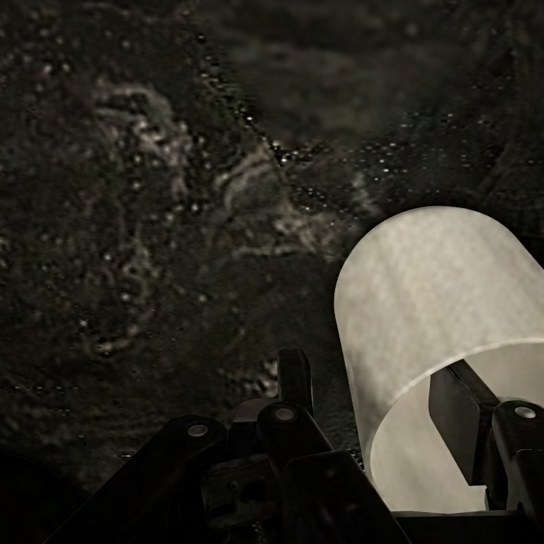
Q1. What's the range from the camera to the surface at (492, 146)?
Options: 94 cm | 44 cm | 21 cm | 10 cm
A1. 21 cm

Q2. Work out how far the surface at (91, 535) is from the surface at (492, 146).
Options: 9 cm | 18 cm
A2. 18 cm

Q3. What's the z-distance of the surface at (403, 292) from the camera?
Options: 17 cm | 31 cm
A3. 17 cm

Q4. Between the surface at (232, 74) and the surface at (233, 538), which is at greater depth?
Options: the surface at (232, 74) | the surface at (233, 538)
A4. the surface at (233, 538)

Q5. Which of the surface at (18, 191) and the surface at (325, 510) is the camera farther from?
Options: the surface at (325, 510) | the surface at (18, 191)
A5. the surface at (18, 191)

